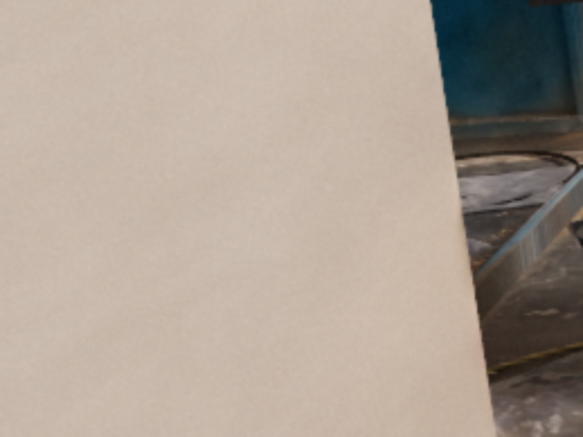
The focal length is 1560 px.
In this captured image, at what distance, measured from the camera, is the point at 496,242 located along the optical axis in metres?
1.90

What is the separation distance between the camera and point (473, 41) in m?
2.32

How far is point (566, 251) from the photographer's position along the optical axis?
5.932 ft

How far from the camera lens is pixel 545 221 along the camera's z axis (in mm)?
1834

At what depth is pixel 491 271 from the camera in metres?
1.66

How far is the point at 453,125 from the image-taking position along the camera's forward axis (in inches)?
93.35

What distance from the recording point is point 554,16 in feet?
7.40

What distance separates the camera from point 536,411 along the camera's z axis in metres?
1.33
